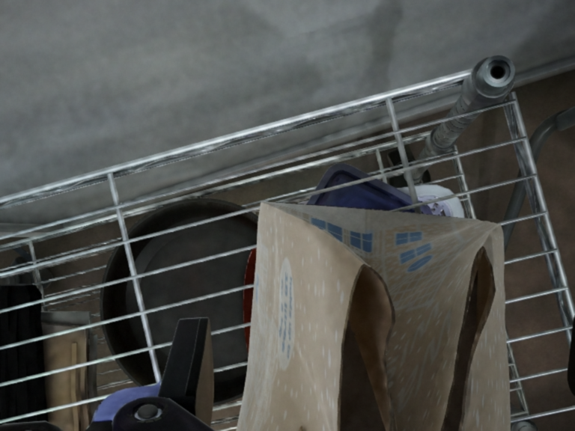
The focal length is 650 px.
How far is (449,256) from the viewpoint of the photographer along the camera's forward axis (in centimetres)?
35.6

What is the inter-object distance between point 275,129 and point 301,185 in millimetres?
973

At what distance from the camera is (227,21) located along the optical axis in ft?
2.06

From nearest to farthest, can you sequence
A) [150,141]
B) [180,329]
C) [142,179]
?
[180,329]
[150,141]
[142,179]

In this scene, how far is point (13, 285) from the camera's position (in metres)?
0.81

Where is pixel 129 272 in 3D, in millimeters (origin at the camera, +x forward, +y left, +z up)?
(839, 205, -74)

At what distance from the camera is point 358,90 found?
1088mm

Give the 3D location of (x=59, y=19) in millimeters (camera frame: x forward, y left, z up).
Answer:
(521, 183, 157)

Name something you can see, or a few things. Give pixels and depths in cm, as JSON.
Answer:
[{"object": "wire rack", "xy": [499, 72], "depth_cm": 49.9}]

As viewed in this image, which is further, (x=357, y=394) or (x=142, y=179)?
(x=142, y=179)

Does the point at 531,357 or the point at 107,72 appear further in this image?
the point at 531,357

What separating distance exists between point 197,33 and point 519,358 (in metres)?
1.13

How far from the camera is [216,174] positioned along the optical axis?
146.4cm

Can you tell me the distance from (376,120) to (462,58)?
1.147 ft

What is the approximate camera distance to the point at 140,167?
56.0 centimetres

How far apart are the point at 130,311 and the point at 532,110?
1.04m

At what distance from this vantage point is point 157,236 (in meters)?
0.84

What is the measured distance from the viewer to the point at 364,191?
0.69 meters
